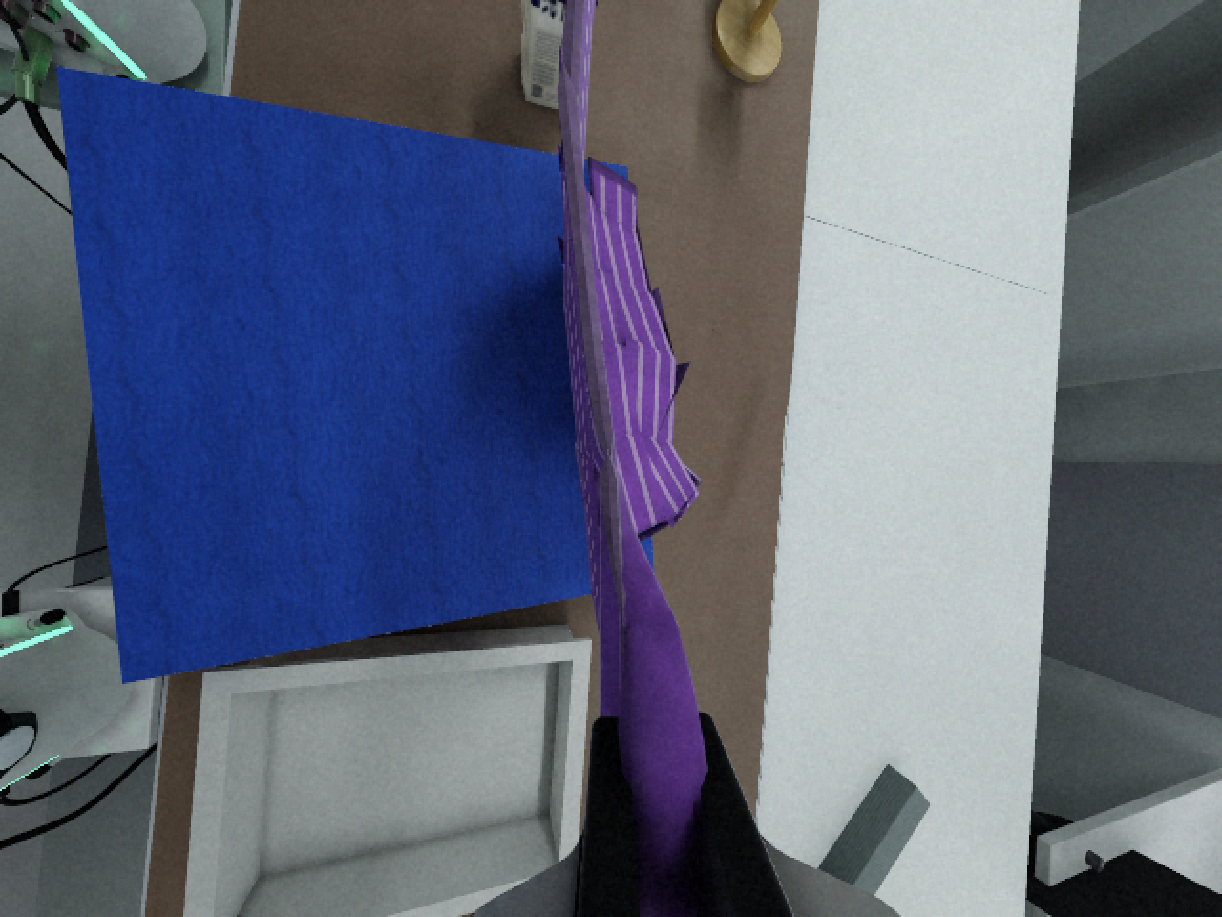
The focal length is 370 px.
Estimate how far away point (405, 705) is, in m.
0.458
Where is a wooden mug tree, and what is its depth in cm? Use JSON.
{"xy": [734, 25], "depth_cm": 58.2}
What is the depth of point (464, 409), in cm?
38.5
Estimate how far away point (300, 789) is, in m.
0.425
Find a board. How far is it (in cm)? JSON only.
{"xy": [338, 472], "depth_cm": 35.1}
